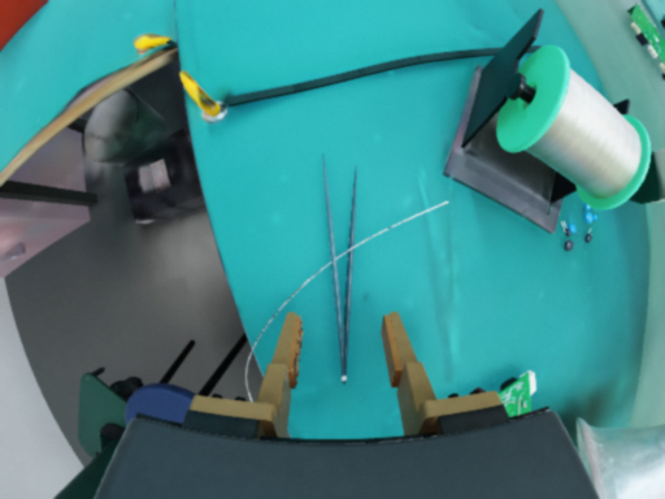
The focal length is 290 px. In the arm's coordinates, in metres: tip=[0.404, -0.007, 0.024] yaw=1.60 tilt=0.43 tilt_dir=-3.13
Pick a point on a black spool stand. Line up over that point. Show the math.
Black spool stand: at (468, 161)
Where the gripper would land: (341, 311)
Offset right in the image ≈ 0.079 m
Offset up in the image ≈ 0.088 m
Image right, in the arm's axes = (cos(yaw), sin(yaw)) = (cos(1.60), sin(1.60)) = (-0.029, 1.000)
Image up, in the arm's axes = (-sin(yaw), cos(yaw)) = (-1.000, -0.029)
Move = offset right * image right + offset up * image up = 0.079 * (-0.029, 1.000) + 0.088 * (-1.000, -0.029) = (-0.090, 0.076) m
Goal = tip + move = (0.404, -0.007) + (-0.090, 0.076) = (0.314, 0.069) m
Distance to move = sqrt((-0.090)^2 + 0.076^2) = 0.118 m
Lined up to begin with (within 0.02 m)? 0.118 >= 0.02, so no
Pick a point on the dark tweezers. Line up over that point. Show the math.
Dark tweezers: at (335, 280)
Where the gripper would land: (341, 311)
Offset right in the image ≈ -0.003 m
Offset up in the image ≈ 0.018 m
Image right, in the arm's axes = (cos(yaw), sin(yaw)) = (cos(1.60), sin(1.60)) = (-0.029, 1.000)
Image up, in the arm's axes = (-sin(yaw), cos(yaw)) = (-1.000, -0.029)
Move = offset right * image right + offset up * image up = -0.003 * (-0.029, 1.000) + 0.018 * (-1.000, -0.029) = (-0.018, -0.004) m
Goal = tip + move = (0.404, -0.007) + (-0.018, -0.004) = (0.386, -0.011) m
Distance to move = sqrt((-0.018)^2 + (-0.004)^2) = 0.018 m
Lined up to begin with (within 0.02 m)? 0.018 < 0.02, so yes
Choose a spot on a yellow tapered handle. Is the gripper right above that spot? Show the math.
Yellow tapered handle: at (150, 39)
Where the gripper would land: (341, 311)
Offset right in the image ≈ -0.148 m
Offset up in the image ≈ 0.201 m
Image right, in the arm's axes = (cos(yaw), sin(yaw)) = (cos(1.60), sin(1.60)) = (-0.029, 1.000)
Image up, in the arm's axes = (-sin(yaw), cos(yaw)) = (-1.000, -0.029)
Move = offset right * image right + offset up * image up = -0.148 * (-0.029, 1.000) + 0.201 * (-1.000, -0.029) = (-0.197, -0.154) m
Goal = tip + move = (0.404, -0.007) + (-0.197, -0.154) = (0.207, -0.161) m
Distance to move = sqrt((-0.197)^2 + (-0.154)^2) = 0.250 m
Lined up (within 0.02 m)? 0.250 >= 0.02, so no
